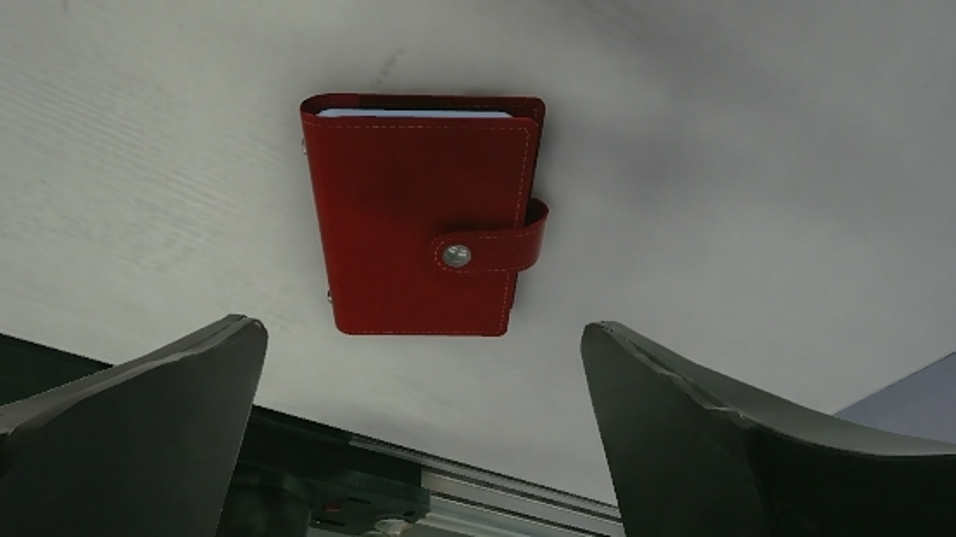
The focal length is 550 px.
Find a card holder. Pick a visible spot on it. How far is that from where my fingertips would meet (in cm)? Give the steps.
Where the fingertips would meet: at (423, 312), depth ≈ 14.4 cm
Card holder: at (415, 258), depth ≈ 20.6 cm
Forward = object depth - fingertip depth = 20.6 - 14.4 = 6.2 cm
Right of the fingertips ≈ -0.4 cm
Down from the fingertips ≈ -1.1 cm
Total distance = √(forward² + right² + down²) = √(6.2² + (-0.4)² + (-1.1)²) = 6.3 cm
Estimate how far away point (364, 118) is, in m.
0.167
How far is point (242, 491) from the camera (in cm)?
29.8
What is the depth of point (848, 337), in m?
0.259
